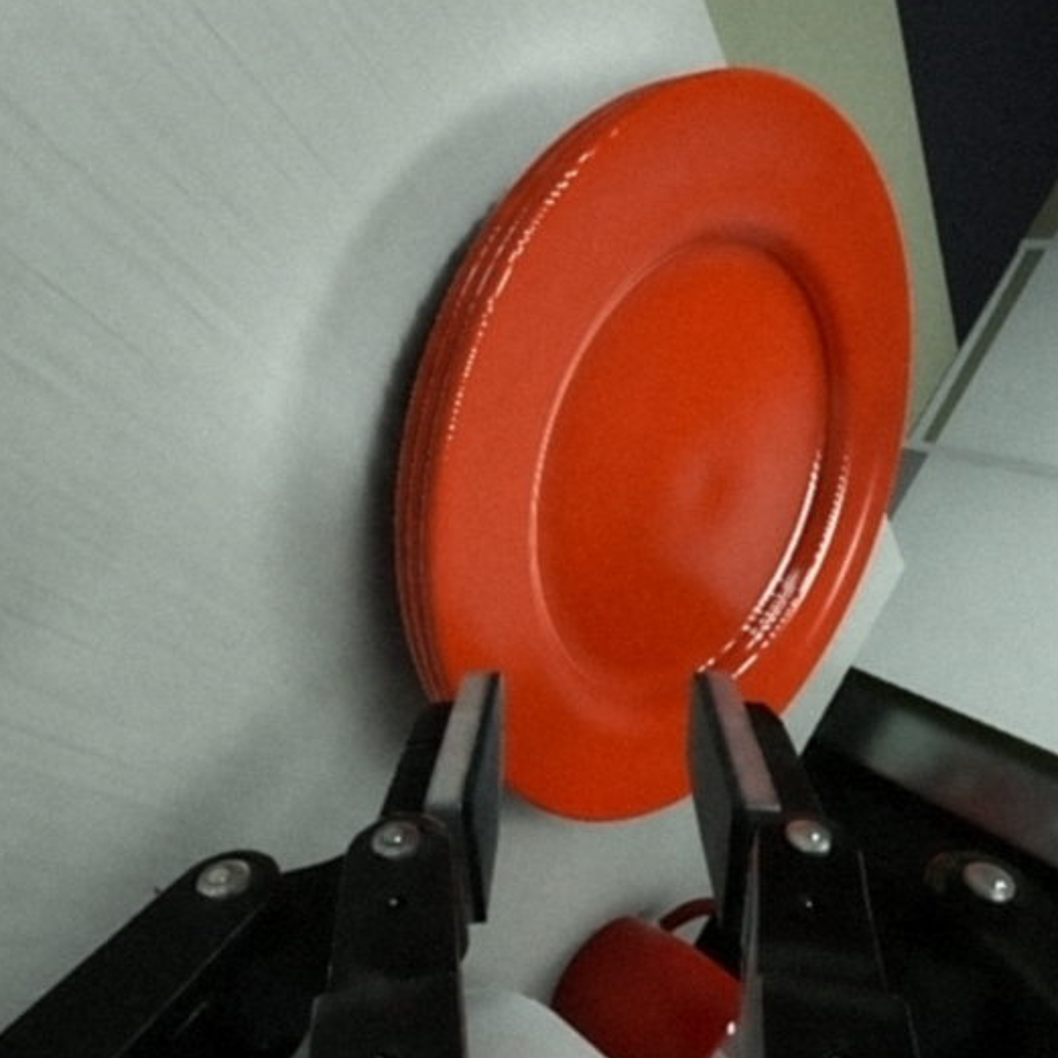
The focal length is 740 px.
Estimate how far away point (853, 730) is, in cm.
51.0
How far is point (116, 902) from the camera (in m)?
0.189
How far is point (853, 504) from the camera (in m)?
0.345
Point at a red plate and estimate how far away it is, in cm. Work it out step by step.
Pixel: (600, 425)
Endpoints: (544, 809), (788, 77)
Size in pixels = √((788 − 544)² + (809 − 77)²) = 772 px
Real size ≈ 24.2 cm
Distance = focal length × real size / size in pixels = 740 × 24.2 / 772 = 23.2 cm
